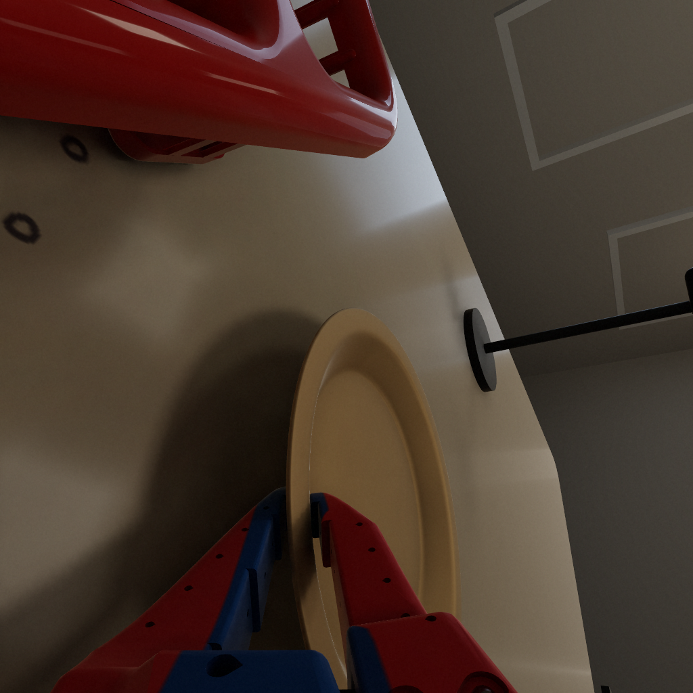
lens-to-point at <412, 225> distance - 15.7 inches
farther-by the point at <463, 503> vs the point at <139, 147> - 9.0 inches
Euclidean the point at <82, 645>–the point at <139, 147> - 4.9 inches
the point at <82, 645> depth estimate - 3.8 inches
